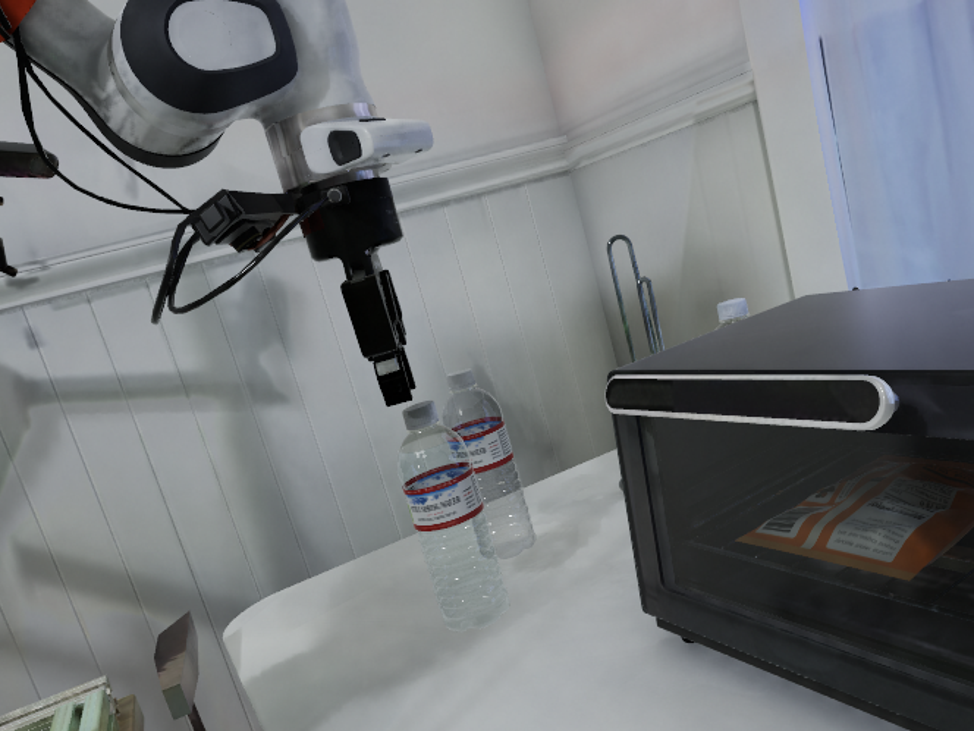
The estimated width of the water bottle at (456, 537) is 0.060 m.
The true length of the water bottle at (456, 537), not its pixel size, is 0.178 m.
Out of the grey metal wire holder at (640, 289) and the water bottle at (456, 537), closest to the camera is the water bottle.
